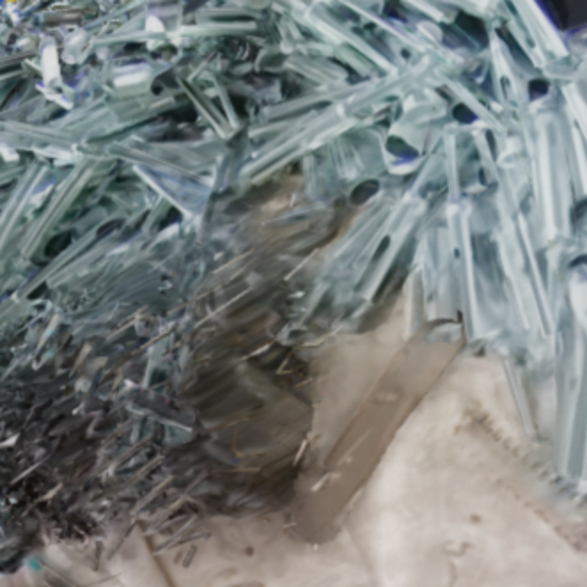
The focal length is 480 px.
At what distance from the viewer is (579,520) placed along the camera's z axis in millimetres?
160

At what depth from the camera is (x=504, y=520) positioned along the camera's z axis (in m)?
0.170

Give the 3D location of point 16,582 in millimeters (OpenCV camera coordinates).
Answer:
(-158, 145, 196)

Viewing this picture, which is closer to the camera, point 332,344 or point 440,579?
point 440,579

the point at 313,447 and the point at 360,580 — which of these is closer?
the point at 360,580

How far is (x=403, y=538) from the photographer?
177mm

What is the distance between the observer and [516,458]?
0.183 metres

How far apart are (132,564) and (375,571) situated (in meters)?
0.113

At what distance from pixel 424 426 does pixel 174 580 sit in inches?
5.28

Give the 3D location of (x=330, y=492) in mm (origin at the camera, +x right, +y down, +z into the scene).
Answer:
(14, 84, 192)

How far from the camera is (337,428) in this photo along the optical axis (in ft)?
0.692

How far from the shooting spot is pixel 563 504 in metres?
0.166

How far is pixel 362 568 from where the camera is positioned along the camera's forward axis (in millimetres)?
173

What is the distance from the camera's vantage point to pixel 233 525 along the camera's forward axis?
0.194 meters

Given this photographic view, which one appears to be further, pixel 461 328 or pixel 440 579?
pixel 461 328

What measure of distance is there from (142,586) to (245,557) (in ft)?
0.176

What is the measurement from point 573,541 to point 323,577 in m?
0.108
